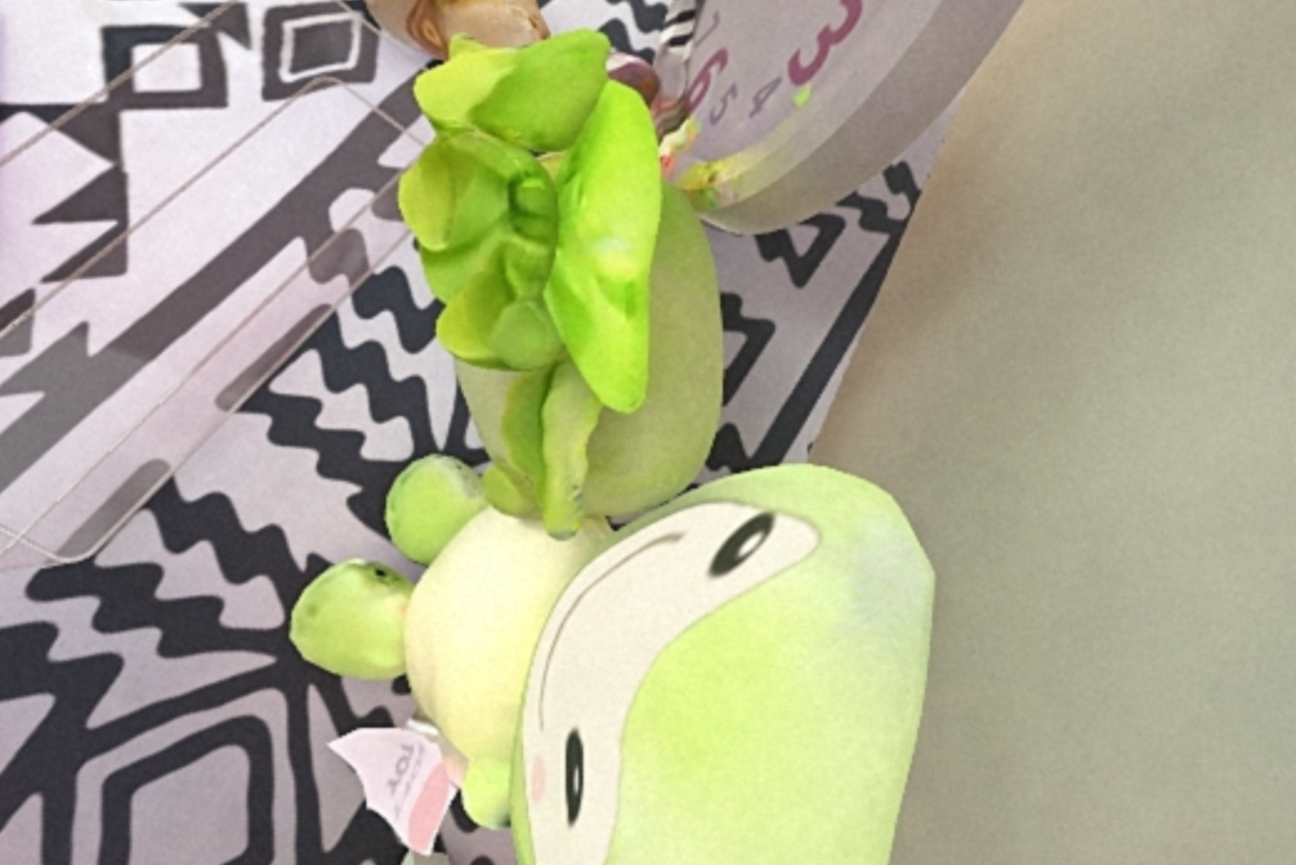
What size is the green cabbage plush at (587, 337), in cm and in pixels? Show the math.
Actual size ≈ 17.3 cm
Endpoints: (500, 47), (639, 510)
Size in the image = √((639 − 500)² + (510 − 47)²) = 483 px
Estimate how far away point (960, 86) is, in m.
0.212
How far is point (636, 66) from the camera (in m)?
0.337
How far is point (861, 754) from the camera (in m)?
0.150
